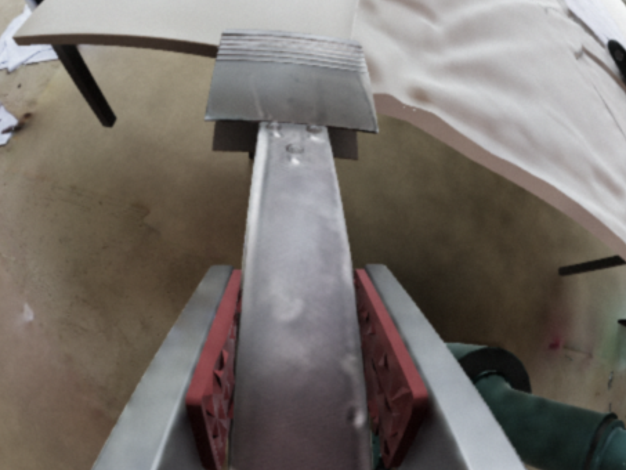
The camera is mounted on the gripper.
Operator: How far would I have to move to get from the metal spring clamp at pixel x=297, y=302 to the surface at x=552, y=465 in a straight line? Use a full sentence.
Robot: A straight line from the metal spring clamp at pixel x=297, y=302 to the surface at x=552, y=465 would be 73.0 centimeters long.
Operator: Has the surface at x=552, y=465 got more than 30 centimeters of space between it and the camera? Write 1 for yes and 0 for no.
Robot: 1
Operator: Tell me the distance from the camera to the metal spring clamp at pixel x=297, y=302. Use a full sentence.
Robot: The metal spring clamp at pixel x=297, y=302 lies at roughly 6.2 centimeters from the camera.
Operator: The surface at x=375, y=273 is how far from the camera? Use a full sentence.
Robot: Relative to the camera, the surface at x=375, y=273 sits at a depth of 6.7 centimeters.
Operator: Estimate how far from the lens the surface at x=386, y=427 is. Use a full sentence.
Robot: The image puts the surface at x=386, y=427 at a depth of 4.0 centimeters.
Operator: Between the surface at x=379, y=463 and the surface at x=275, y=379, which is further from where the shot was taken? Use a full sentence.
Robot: Of the two, the surface at x=275, y=379 and the surface at x=379, y=463, the farther is the surface at x=379, y=463.
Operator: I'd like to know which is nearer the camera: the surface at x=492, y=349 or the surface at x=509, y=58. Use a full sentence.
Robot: Between the surface at x=509, y=58 and the surface at x=492, y=349, the nearer to the camera turns out to be the surface at x=509, y=58.
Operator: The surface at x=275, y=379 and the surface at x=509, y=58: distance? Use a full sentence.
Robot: Taking depth into account, the surface at x=275, y=379 and the surface at x=509, y=58 are 34.8 centimeters apart.
